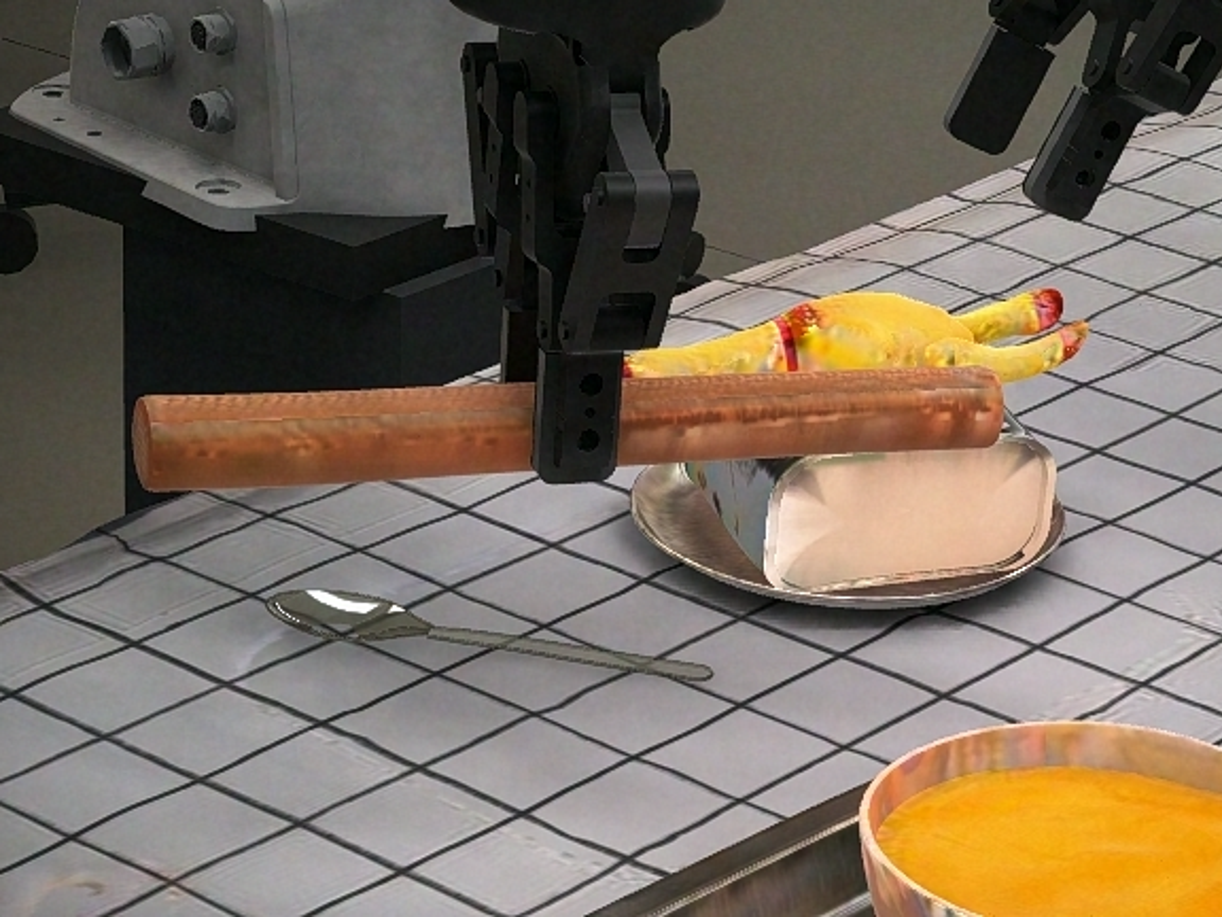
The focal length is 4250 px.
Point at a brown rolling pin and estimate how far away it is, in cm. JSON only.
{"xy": [262, 457], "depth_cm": 110.7}
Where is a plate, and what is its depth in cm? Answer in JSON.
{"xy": [660, 518], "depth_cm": 134.0}
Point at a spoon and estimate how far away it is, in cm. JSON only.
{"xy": [308, 610], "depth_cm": 126.5}
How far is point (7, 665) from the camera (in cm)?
122.3
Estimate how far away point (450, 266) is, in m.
1.565
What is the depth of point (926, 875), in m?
1.036
